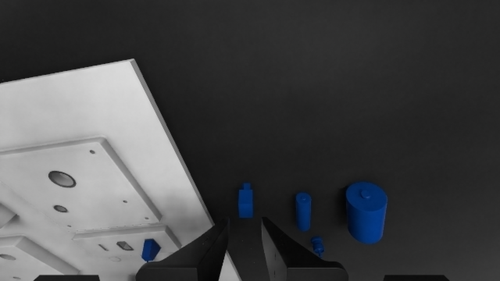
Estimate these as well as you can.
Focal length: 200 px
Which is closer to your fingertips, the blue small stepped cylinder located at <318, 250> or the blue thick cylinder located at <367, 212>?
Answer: Of the blue small stepped cylinder located at <318, 250> and the blue thick cylinder located at <367, 212>, the manipulator's fingertips sit nearer to the blue thick cylinder.
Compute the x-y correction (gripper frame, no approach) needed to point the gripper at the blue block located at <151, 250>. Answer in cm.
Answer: The alignment correction needed for the blue block located at <151, 250> in the tool frame is 10.9 cm to the left and 7.4 cm down.
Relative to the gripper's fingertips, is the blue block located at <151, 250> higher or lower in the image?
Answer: The blue block located at <151, 250> is lower in the image.
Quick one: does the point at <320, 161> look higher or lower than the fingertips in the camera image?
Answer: The point at <320, 161> is higher in the camera image.
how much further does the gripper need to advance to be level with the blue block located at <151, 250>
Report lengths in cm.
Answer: The approach-axis offset between the TCP and the blue block located at <151, 250> is 4.2 cm.
